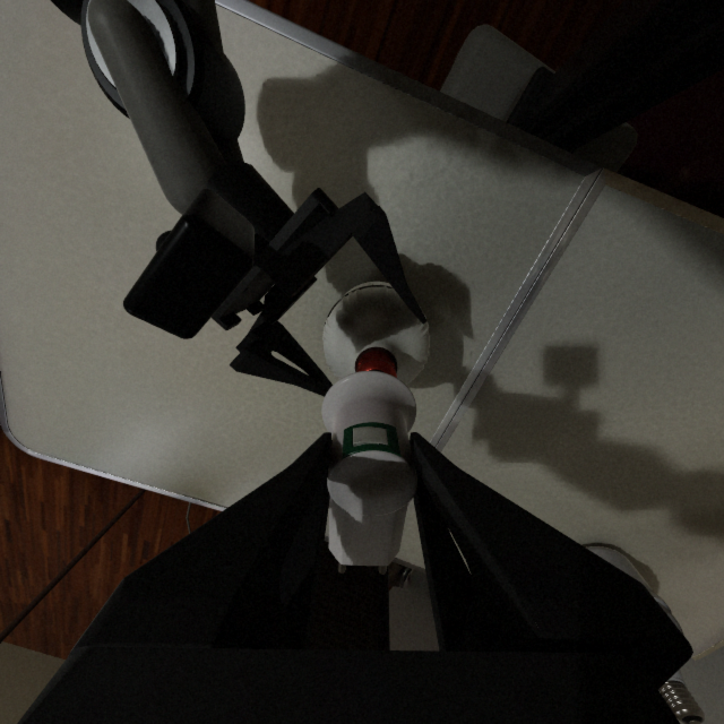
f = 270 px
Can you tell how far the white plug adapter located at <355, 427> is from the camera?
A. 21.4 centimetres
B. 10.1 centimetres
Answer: B
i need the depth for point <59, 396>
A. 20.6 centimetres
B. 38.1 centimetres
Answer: B
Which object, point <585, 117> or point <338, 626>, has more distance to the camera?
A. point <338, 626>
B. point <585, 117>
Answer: A
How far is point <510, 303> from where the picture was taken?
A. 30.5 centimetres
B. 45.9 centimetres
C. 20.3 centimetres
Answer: A
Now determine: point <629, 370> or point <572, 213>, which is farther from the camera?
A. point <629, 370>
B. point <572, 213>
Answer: A
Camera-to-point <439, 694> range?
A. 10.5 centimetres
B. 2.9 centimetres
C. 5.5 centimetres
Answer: B
